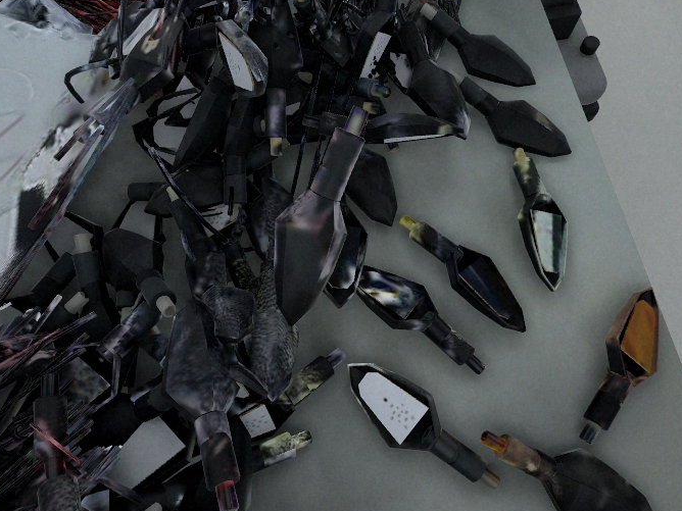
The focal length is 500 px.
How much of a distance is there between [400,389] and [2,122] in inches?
13.98

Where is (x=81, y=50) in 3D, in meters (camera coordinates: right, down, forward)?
(-0.210, -0.166, 0.403)

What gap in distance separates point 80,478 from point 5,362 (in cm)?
8.9

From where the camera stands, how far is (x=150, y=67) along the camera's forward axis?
334 mm

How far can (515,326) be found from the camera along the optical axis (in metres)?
0.362

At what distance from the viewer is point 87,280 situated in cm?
36.3

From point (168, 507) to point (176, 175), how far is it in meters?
0.240

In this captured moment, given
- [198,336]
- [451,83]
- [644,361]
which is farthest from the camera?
[451,83]

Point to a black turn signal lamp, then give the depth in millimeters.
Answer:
(488, 61), 451 millimeters

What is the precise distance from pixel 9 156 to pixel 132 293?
137 mm

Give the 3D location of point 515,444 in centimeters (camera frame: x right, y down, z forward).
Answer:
(11.5, 12.5, 32.6)

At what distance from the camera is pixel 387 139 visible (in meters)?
0.383

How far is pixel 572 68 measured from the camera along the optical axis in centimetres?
121.1

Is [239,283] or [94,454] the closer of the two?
[94,454]

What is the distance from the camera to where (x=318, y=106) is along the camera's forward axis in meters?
0.421

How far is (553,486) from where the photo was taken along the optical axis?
1.075ft

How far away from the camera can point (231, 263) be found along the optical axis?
0.384 metres

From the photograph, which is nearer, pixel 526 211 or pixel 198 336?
pixel 198 336
